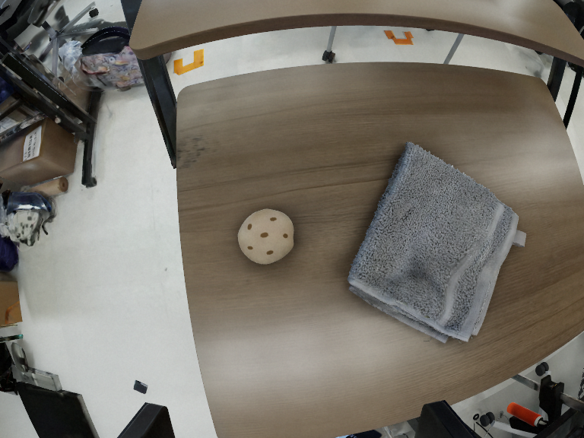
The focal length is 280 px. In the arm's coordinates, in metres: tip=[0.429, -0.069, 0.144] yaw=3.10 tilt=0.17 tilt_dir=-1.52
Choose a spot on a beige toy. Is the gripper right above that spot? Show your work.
Beige toy: at (275, 239)
Where the gripper would land: (296, 320)
Error right in the picture ≈ -0.018 m
Error up in the picture ≈ 0.080 m
Picture right, in the arm's axes = (cos(yaw), sin(yaw)) = (cos(3.10), sin(3.10)) = (-0.999, 0.042)
Picture up, in the arm's axes = (-sin(yaw), cos(yaw)) = (-0.042, -0.999)
Move = error right × picture right + error up × picture up = -0.018 × (-0.999, 0.042) + 0.080 × (-0.042, -0.999) = (0.015, -0.081) m
New position = tip + move = (0.429, -0.069) + (0.015, -0.081) = (0.444, -0.150) m
Distance to move = √(0.015² + (-0.081)²) = 0.082 m
Lined up (within 0.02 m)? 0.082 ≥ 0.02, so no
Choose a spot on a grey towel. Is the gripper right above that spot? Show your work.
Grey towel: at (448, 236)
Where the gripper would land: (296, 320)
Error right in the picture ≈ 0.156 m
Error up in the picture ≈ 0.082 m
Picture right, in the arm's axes = (cos(yaw), sin(yaw)) = (cos(3.10), sin(3.10)) = (-0.999, 0.042)
Picture up, in the arm's axes = (-sin(yaw), cos(yaw)) = (-0.042, -0.999)
Move = error right × picture right + error up × picture up = 0.156 × (-0.999, 0.042) + 0.082 × (-0.042, -0.999) = (-0.159, -0.075) m
New position = tip + move = (0.429, -0.069) + (-0.159, -0.075) = (0.270, -0.144) m
Distance to move = √((-0.159)² + (-0.075)²) = 0.176 m
Lined up (within 0.02 m)? 0.176 ≥ 0.02, so no
